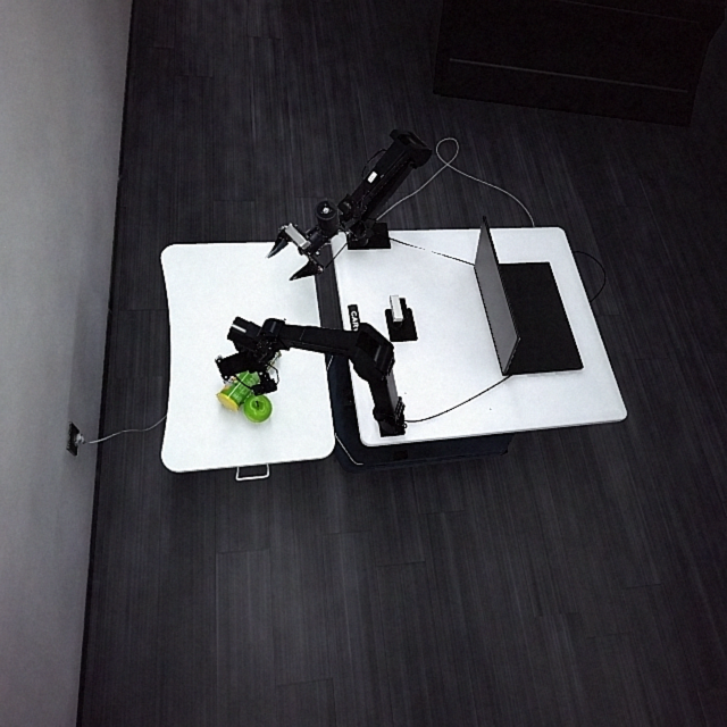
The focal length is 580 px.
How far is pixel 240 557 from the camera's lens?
81.42 inches

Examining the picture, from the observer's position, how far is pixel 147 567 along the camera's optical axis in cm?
200.6

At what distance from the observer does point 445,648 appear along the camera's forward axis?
2.05 meters

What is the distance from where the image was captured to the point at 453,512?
7.419 ft

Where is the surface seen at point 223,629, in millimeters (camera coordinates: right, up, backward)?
(-479, -909, -1964)

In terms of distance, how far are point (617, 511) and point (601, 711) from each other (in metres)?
0.73

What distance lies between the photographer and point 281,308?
5.776ft

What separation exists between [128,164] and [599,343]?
7.291 feet

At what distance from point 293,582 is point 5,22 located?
185.4cm

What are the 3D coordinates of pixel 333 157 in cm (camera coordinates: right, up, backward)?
(-15.3, 104.5, -291.8)

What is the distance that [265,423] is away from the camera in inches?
63.12

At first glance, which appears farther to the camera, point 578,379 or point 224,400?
point 578,379

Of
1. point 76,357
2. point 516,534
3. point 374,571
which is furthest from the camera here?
point 516,534

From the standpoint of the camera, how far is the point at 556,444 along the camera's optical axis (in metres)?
2.46

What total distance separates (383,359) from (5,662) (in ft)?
3.53

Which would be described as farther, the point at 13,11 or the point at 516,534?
the point at 516,534

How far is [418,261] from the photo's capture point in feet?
5.93
